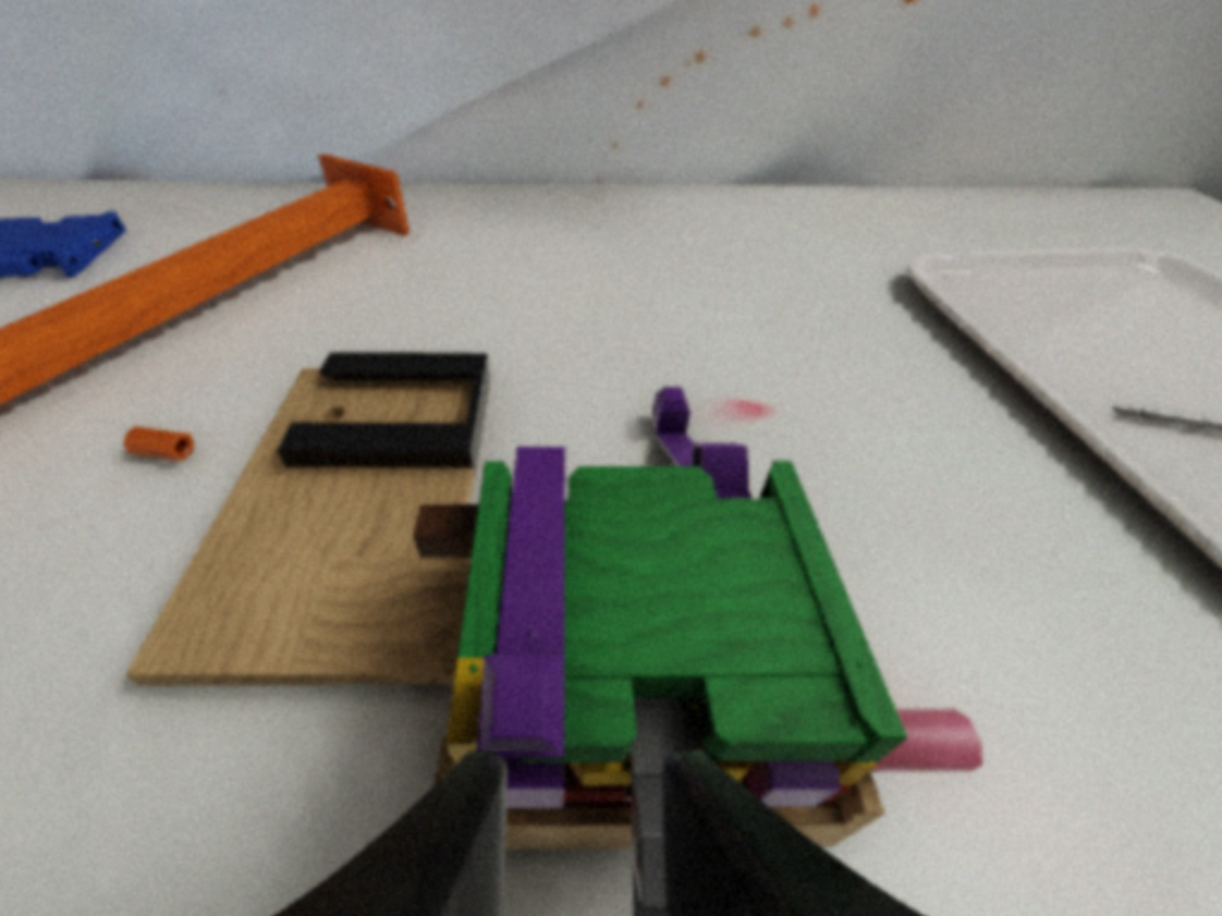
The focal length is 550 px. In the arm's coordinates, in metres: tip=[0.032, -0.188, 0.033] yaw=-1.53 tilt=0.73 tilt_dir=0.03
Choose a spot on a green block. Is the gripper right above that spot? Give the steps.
Green block: at (639, 603)
Where the gripper would land: (574, 899)
Offset right in the picture ≈ 0.013 m
Offset up in the picture ≈ 0.042 m
Picture right, in the arm's axes = (cos(yaw), sin(yaw)) = (cos(-1.53), sin(-1.53)) = (0.041, -0.999)
Picture up, in the arm's axes = (-sin(yaw), cos(yaw)) = (0.999, 0.041)
Move = offset right * picture right + offset up * picture up = 0.013 * (0.041, -0.999) + 0.042 * (0.999, 0.041) = (0.042, -0.011) m
Goal = tip + move = (0.032, -0.188) + (0.042, -0.011) = (0.074, -0.199) m
Length of the move = sqrt(0.042^2 + (-0.011)^2) = 0.043 m
Lined up (within 0.02 m)? 0.043 >= 0.02, so no
